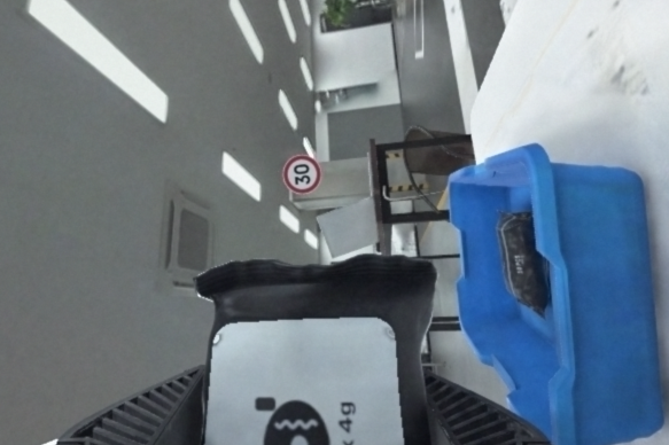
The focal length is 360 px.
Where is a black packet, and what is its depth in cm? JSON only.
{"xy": [516, 262], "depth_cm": 41.3}
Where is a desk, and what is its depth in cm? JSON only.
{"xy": [386, 229], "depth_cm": 146.2}
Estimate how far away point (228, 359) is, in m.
0.106
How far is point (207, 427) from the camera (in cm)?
10.1
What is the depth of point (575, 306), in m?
0.245
